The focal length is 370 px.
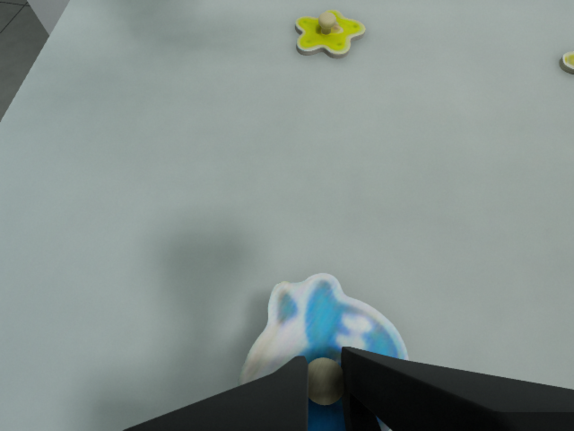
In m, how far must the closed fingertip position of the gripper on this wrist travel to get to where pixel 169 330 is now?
0.088

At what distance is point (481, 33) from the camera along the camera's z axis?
0.261 metres

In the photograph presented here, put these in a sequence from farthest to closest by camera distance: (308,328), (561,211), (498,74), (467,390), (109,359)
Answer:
(498,74) → (561,211) → (109,359) → (308,328) → (467,390)

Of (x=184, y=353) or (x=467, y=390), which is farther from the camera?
(x=184, y=353)

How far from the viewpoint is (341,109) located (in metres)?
0.229

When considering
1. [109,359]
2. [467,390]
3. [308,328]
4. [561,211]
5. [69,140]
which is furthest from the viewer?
[69,140]

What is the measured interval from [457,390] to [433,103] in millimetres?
219

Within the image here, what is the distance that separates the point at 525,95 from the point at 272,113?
158mm

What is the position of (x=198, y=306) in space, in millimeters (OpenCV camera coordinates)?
(-41, 42, 173)

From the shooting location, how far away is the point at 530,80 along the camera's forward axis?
23.9 centimetres

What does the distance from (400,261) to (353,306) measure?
0.070 m

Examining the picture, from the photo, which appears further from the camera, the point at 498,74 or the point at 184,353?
the point at 498,74

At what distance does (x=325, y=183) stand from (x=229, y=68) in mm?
108

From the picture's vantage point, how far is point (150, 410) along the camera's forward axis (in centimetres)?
15.3

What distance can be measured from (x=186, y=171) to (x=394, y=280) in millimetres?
124

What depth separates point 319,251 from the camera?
0.185m

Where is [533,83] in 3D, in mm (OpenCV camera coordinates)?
(157, -84, 238)

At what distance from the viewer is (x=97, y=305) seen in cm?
17.3

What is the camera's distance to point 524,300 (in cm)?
17.3

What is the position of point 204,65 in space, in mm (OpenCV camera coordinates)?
(-55, -99, 248)

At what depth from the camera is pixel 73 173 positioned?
0.683ft

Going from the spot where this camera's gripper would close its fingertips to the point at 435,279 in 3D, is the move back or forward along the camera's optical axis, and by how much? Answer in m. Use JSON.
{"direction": "forward", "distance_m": 0.072}

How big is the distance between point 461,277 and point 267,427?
0.165m

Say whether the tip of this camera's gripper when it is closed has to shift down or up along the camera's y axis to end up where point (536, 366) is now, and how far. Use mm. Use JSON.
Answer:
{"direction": "down", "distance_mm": 19}

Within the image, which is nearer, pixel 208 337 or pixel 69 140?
pixel 208 337

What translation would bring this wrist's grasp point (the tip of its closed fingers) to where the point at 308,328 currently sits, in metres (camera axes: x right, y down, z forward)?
(-0.003, -0.010, 0.011)

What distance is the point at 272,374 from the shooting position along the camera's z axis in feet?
0.233
